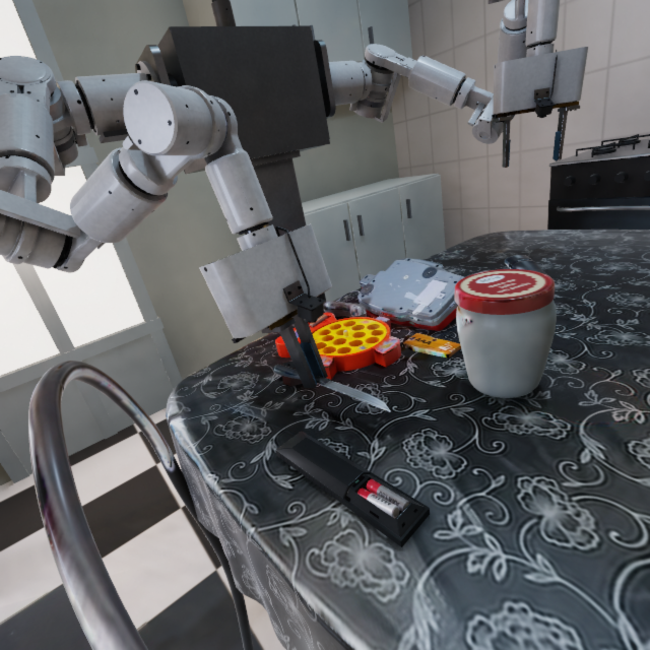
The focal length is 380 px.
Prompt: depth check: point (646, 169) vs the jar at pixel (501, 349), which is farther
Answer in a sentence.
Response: I'd go with point (646, 169).

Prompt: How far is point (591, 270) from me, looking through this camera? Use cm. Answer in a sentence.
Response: It's roughly 75.8 cm from the lens.

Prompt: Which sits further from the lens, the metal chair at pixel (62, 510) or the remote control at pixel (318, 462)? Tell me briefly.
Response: The remote control.

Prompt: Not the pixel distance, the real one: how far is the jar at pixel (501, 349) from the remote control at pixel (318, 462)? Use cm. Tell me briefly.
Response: ~23.0 cm

